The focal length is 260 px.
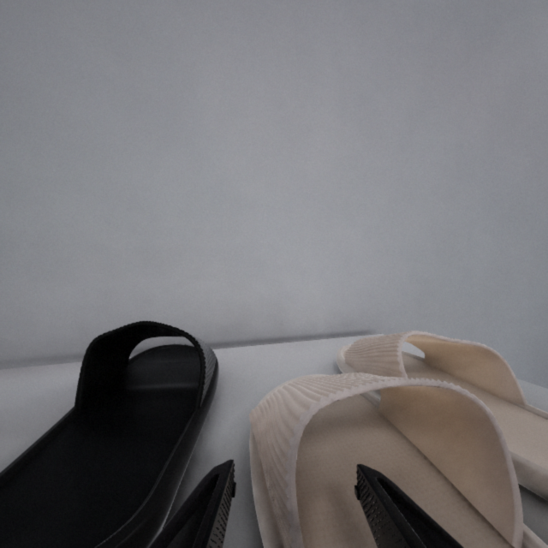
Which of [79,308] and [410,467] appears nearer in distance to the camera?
[410,467]

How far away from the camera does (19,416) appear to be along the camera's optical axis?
198 mm

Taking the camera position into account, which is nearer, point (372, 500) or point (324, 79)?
point (372, 500)

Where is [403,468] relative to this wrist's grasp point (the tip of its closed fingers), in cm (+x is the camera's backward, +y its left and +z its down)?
(-4.1, -5.9, 2.8)

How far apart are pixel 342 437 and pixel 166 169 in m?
0.36

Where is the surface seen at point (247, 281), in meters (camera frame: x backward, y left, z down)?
(-0.380, 0.040, 0.011)

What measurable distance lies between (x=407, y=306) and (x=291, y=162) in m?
0.32

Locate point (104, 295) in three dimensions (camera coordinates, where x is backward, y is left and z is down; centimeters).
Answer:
(-32.8, 21.6, 2.8)

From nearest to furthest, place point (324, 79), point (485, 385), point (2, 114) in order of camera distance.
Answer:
point (485, 385) < point (2, 114) < point (324, 79)

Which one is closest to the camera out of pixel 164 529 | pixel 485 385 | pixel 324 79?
pixel 164 529

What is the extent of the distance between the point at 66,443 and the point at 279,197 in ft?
1.16

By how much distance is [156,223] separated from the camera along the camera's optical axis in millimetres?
345

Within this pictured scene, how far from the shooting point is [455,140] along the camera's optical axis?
497 mm

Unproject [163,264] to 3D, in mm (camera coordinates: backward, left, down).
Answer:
(-348, 149, -13)

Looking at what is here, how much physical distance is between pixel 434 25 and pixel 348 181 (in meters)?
0.36

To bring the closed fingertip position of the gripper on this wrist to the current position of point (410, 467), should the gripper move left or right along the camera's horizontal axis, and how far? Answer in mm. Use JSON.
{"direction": "right", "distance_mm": 62}

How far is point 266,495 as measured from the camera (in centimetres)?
11.2

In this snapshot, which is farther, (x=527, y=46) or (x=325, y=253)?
(x=527, y=46)

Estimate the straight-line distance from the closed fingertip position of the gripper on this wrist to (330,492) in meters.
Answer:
0.04

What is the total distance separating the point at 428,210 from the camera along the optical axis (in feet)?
1.57

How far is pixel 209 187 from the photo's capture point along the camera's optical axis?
1.195ft

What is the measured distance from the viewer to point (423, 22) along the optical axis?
0.47 metres

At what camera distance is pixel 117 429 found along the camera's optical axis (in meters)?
0.16

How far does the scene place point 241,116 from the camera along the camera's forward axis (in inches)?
14.86

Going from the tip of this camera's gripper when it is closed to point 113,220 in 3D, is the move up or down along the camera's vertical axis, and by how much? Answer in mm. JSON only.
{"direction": "up", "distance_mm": 139}

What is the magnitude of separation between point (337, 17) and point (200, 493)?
2.004 ft

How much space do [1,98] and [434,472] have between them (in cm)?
52.3
